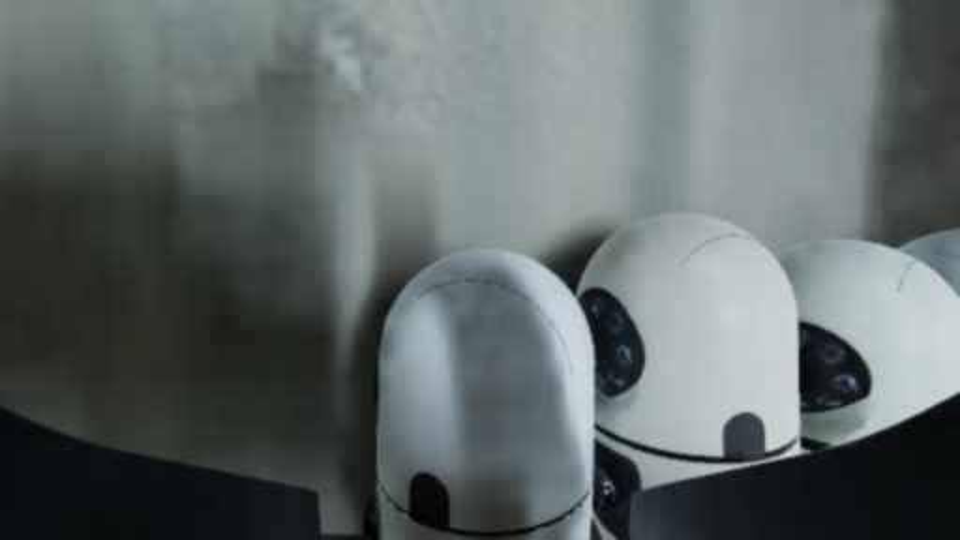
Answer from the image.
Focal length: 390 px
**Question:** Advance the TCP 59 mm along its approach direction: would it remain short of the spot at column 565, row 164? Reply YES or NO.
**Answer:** YES

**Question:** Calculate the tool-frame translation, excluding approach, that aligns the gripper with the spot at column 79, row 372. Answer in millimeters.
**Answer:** Left: 142 mm, up: 14 mm

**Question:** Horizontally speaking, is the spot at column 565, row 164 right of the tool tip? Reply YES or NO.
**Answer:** YES

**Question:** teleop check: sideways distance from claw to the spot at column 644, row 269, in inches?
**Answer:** Right: 1.9 in

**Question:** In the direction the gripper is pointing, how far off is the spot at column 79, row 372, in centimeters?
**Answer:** About 4.9 cm

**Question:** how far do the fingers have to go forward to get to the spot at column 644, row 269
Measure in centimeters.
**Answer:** About 3.0 cm

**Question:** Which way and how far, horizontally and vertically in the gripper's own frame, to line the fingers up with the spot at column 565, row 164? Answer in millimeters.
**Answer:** Right: 36 mm, up: 90 mm

